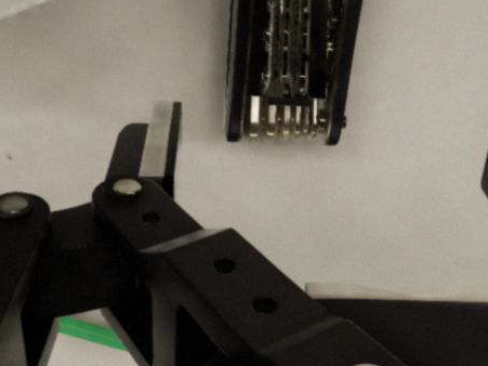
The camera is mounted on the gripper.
[INFO] required lateral move for point x=418, y=81: right
[INFO] gripper line to point x=291, y=171, vertical (wrist cam): down 6.4 cm
[INFO] point x=418, y=81 ahead of fingertips along the gripper's axis: 8.9 cm
[INFO] fingertips to point x=291, y=171 along approach axis: 8.9 cm
